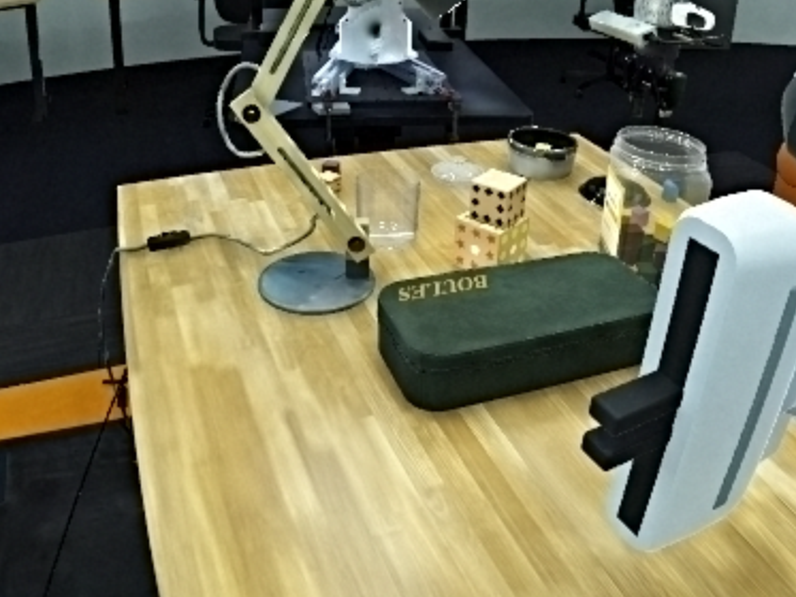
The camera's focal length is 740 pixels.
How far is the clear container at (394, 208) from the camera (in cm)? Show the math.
Real size ≈ 8.3 cm
Opposite edges: (356, 208), (418, 208)
Size in the image = 418 - 356 = 62 px
Depth = focal length * real size / size in the image = 740 * 8.3 / 62 = 99.1 cm
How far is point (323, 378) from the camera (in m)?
0.762
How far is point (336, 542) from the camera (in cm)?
57.4
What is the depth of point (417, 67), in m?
1.508
